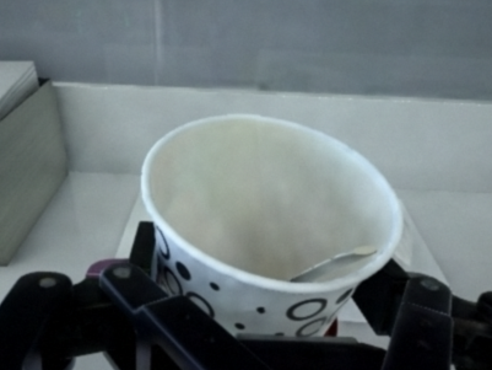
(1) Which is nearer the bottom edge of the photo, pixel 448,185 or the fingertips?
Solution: The fingertips.
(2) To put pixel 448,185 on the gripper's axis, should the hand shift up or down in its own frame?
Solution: Down.
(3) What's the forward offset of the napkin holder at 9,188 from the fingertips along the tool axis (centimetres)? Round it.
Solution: 19 cm.
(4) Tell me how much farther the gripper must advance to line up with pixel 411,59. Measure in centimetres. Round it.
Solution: 28 cm.
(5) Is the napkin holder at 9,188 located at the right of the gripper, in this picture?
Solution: No.
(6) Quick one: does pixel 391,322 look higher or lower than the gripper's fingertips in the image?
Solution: Lower.
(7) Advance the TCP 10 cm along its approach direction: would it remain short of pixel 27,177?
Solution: Yes.
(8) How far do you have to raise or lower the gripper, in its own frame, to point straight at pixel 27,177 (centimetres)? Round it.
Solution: Down by 4 cm.
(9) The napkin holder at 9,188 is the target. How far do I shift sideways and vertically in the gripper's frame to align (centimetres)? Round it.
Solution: Left by 17 cm / down by 4 cm.
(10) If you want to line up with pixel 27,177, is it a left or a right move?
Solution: Left.
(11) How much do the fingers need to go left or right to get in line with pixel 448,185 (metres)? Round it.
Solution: Right by 0.27 m.
